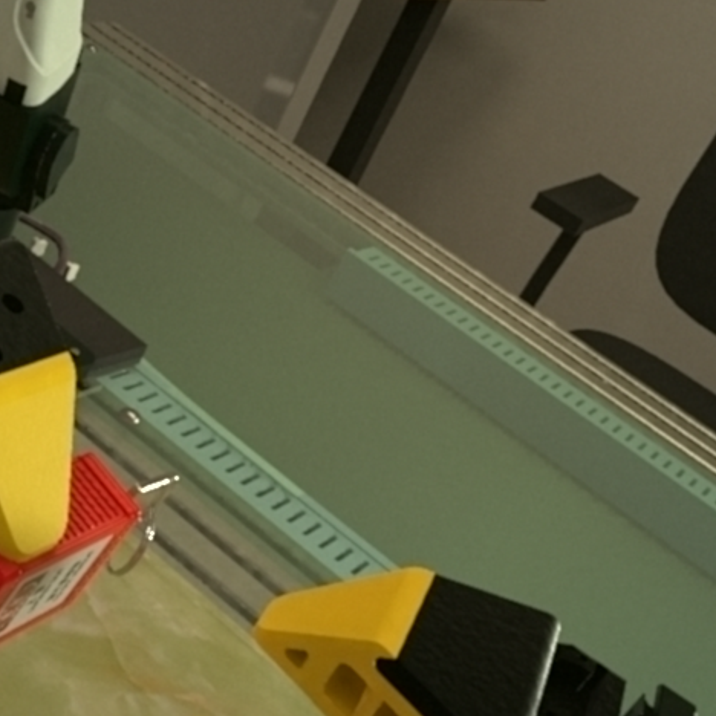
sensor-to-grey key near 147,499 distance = 13.5 inches.
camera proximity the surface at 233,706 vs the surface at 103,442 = The surface at 233,706.
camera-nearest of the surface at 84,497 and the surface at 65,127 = The surface at 84,497.
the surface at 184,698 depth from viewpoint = 23.3 inches.
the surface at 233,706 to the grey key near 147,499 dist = 11.2 inches.
